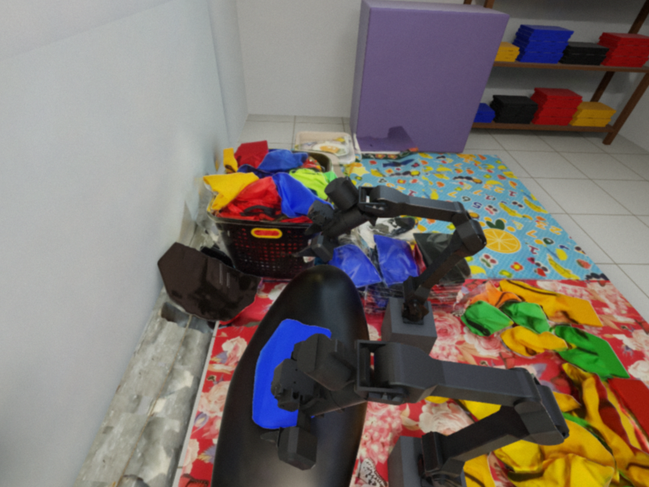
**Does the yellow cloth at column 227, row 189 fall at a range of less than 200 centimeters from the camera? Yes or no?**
Yes.

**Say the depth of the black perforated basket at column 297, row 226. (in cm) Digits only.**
115.0

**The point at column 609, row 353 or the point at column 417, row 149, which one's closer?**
point at column 609, row 353

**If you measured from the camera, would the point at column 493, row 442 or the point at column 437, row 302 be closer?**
point at column 493, row 442

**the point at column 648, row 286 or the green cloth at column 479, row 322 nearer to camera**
green cloth at column 479, row 322

